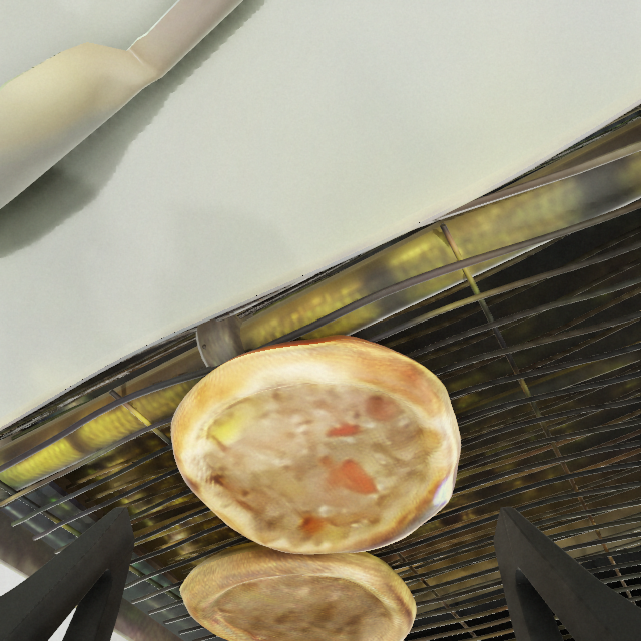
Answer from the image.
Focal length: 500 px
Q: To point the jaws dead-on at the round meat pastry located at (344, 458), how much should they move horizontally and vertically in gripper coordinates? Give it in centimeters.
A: Go 1.0cm to the right and 1.7cm down.
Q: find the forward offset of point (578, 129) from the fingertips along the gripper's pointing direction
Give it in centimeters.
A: About 2.7cm, forward only.
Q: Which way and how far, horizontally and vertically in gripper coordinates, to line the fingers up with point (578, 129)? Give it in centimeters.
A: Shift 6.2cm to the right and 9.7cm up.
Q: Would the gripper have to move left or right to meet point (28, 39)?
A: Confirmed: left.
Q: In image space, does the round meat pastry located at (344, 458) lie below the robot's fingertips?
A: No.
